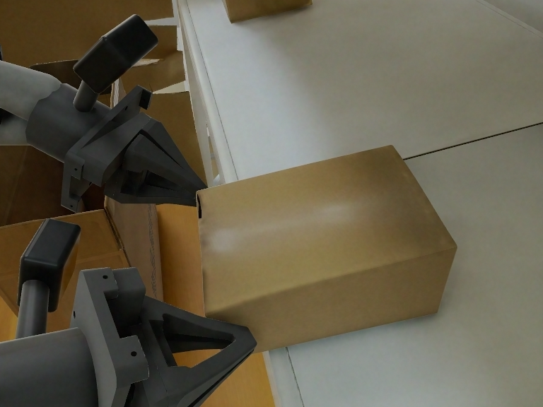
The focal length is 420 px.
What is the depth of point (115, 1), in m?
0.911
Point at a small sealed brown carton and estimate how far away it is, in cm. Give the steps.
Position in the image: (307, 278)
Opposite edges: (202, 275), (442, 222)
Size in the image = sqrt((442 - 202)^2 + (275 - 222)^2) = 246 px
True size ≈ 16.6 cm
Depth = focal length * true size / size in the image = 420 * 16.6 / 246 = 28.3 cm
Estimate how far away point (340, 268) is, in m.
0.268
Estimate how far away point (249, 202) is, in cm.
31.9
